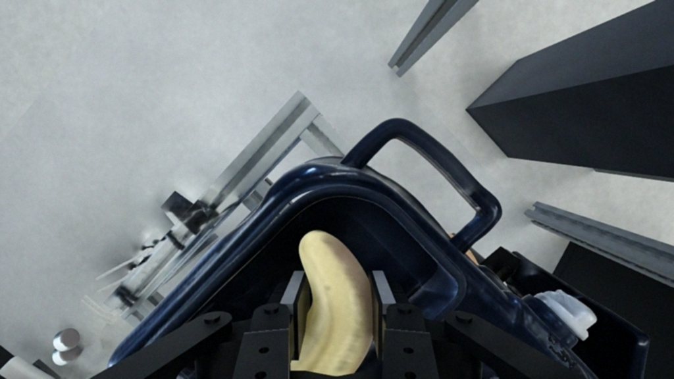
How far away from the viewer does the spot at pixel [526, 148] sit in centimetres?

56.1 cm.

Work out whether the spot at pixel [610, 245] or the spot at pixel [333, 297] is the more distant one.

It would be the spot at pixel [610, 245].

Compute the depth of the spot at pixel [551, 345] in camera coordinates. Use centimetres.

It's about 15.5 cm away.

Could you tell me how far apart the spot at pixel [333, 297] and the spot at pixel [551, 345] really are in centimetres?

Straight line: 11.7 cm.

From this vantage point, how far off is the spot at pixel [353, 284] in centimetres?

12.9 cm or so.

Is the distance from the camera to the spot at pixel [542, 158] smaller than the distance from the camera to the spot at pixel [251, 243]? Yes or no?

No.

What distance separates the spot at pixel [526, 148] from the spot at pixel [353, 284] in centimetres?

That's roughly 55.8 cm.

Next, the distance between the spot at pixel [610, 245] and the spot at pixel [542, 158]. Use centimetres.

Looks like 16.6 cm.

